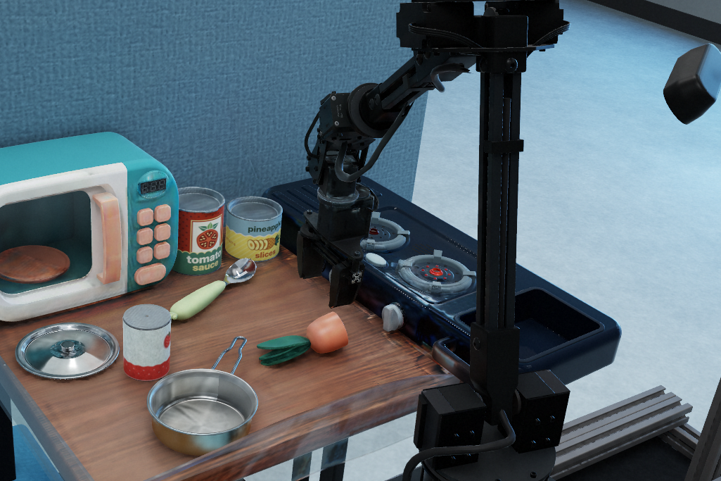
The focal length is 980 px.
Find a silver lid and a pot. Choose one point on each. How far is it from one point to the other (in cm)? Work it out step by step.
Silver lid: at (71, 344), depth ≈ 96.4 cm
Pot: at (200, 394), depth ≈ 92.4 cm
Offset across the image ≈ 13.9 cm
Depth offset = 96.4 - 92.4 = 4.0 cm
Total distance = sqrt(offset across the image^2 + depth offset^2) = sqrt(13.9^2 + 4.0^2) = 14.5 cm
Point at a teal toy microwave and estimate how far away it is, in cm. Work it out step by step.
Location: (60, 218)
Edge pixels: (47, 140), (75, 306)
Apparent size = sqrt((75 - 47)^2 + (306 - 140)^2) = 168 px
True size ≈ 17.6 cm
Distance from the camera = focal length * true size / apparent size = 980 * 17.6 / 168 = 102.7 cm
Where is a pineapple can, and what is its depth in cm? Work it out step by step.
Location: (242, 233)
Edge pixels: (225, 227), (280, 230)
Apparent size = sqrt((280 - 225)^2 + (230 - 227)^2) = 55 px
True size ≈ 6.5 cm
Distance from the camera = focal length * true size / apparent size = 980 * 6.5 / 55 = 115.8 cm
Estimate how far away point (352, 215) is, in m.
0.94
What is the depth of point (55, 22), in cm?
100.3
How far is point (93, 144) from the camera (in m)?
1.04
